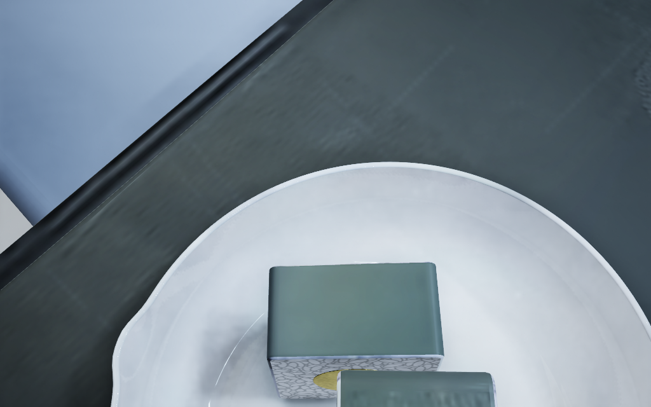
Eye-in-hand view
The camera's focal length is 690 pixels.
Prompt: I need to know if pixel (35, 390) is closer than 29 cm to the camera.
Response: Yes

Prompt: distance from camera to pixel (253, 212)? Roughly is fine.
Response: The depth is 17 cm.

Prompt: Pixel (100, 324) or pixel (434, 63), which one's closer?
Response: Pixel (100, 324) is closest.

